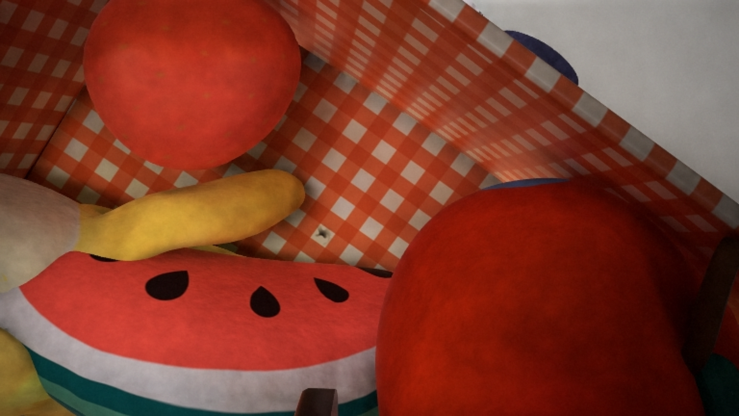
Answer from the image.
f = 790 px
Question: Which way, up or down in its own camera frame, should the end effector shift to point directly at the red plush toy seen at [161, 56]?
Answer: up

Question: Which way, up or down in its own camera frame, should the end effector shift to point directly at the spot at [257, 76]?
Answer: up

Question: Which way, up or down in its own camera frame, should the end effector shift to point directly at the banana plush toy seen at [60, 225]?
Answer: up

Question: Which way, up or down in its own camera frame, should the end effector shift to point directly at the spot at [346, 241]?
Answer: up

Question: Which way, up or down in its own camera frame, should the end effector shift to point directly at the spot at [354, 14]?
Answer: up

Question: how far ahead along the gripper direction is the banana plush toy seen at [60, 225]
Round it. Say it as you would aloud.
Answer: three centimetres

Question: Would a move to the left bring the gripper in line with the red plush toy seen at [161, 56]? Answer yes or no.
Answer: yes

